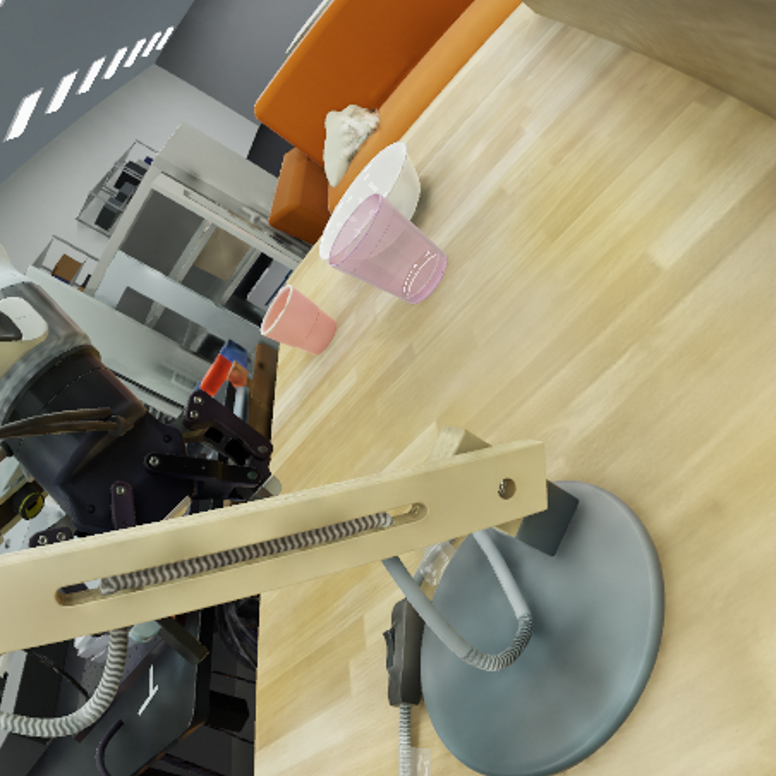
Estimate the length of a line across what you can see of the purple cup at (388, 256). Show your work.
Physical span ≈ 6.4 cm
Edge pixels: (374, 286), (408, 219)
Span in the image = √((408 − 374)² + (286 − 219)²) = 75 px
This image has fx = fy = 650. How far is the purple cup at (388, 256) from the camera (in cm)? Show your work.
Depth = focal length × physical span ÷ span in the image = 650 × 6.4 ÷ 75 = 55.5 cm
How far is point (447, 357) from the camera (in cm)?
47.8
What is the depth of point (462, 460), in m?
0.246
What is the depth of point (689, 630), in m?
0.229
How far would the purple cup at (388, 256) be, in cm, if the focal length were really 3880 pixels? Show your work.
Depth = focal length × physical span ÷ span in the image = 3880 × 6.4 ÷ 75 = 331.1 cm
